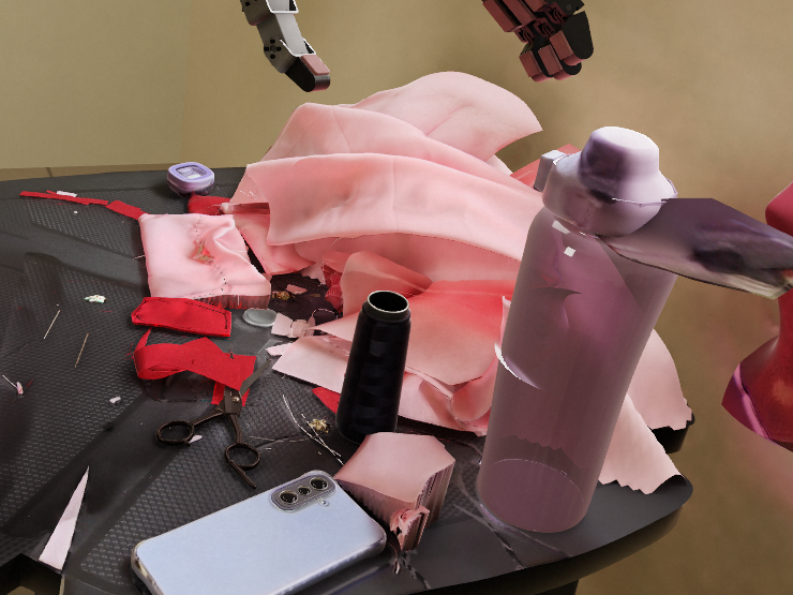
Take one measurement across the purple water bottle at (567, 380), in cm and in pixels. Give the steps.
True size ≈ 9.8 cm
Edge pixels: (496, 353), (623, 402)
Size in the image = √((623 − 496)² + (402 − 353)²) = 136 px
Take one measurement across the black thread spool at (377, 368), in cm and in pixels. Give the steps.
True size ≈ 4.6 cm
Edge pixels: (347, 364), (403, 373)
Size in the image = √((403 − 347)² + (373 − 364)²) = 57 px
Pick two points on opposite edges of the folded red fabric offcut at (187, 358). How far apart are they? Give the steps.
True size ≈ 10.1 cm
Edge pixels: (132, 352), (246, 366)
Size in the image = √((246 − 132)² + (366 − 352)²) = 115 px
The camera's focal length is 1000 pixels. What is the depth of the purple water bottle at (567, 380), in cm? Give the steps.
Distance = focal length × true size / size in the image = 1000 × 9.8 / 136 = 72.1 cm
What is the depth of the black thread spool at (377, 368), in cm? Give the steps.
Distance = focal length × true size / size in the image = 1000 × 4.6 / 57 = 80.7 cm
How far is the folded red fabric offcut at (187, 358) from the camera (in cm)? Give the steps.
Distance = focal length × true size / size in the image = 1000 × 10.1 / 115 = 87.8 cm
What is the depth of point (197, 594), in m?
0.654
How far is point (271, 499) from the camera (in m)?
0.743
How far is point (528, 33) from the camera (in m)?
0.771
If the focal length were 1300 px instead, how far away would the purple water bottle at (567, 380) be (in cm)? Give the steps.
Distance = focal length × true size / size in the image = 1300 × 9.8 / 136 = 93.7 cm
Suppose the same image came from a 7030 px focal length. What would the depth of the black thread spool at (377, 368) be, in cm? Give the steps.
Distance = focal length × true size / size in the image = 7030 × 4.6 / 57 = 567.3 cm
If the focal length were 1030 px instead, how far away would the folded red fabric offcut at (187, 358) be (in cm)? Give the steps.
Distance = focal length × true size / size in the image = 1030 × 10.1 / 115 = 90.5 cm
